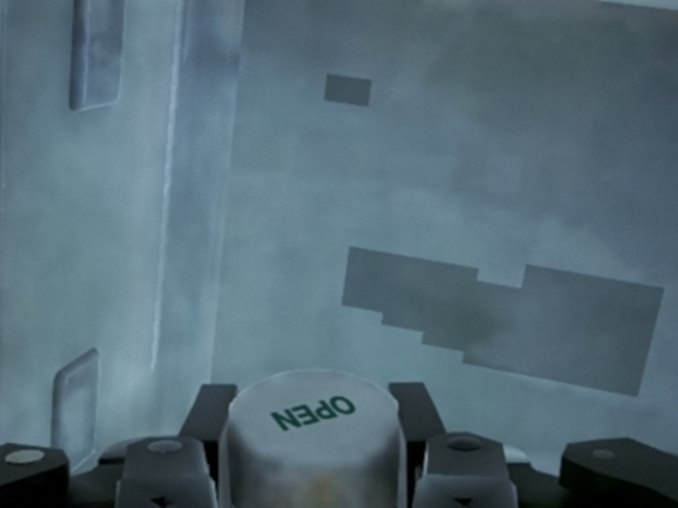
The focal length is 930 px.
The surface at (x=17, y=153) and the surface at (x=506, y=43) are 13.5 cm apart.
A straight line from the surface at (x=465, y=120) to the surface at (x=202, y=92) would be 7.8 cm long.
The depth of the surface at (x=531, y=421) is 29.1 cm.
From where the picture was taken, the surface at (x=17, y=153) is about 20.5 cm away.
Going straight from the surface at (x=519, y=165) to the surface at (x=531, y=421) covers 8.0 cm.
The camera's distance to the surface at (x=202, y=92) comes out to 27.8 cm.
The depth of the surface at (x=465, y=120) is 26.9 cm.
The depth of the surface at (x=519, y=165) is 27.0 cm.
